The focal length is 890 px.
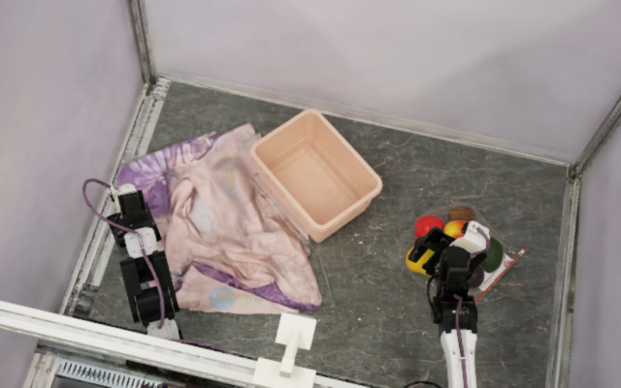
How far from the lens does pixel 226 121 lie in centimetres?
242.5

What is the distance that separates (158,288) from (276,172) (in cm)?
72.4

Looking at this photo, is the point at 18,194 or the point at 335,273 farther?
the point at 335,273

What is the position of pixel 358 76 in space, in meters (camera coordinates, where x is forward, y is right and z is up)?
(2.328, 0.126, 0.309)

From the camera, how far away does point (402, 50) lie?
7.205ft

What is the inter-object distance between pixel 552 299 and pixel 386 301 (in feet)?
1.38

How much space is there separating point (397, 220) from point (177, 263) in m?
0.58

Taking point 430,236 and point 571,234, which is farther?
point 571,234

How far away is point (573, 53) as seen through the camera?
2.06 metres

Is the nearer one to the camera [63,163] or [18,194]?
[18,194]

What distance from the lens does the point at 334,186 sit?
2349 millimetres

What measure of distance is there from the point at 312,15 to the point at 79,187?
705 millimetres

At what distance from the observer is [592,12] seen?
193.1 centimetres

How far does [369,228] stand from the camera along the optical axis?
7.556ft

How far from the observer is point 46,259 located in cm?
204.0

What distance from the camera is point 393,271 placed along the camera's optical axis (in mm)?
2253

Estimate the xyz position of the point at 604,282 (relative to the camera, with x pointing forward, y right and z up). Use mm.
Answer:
(2092, 691, -209)
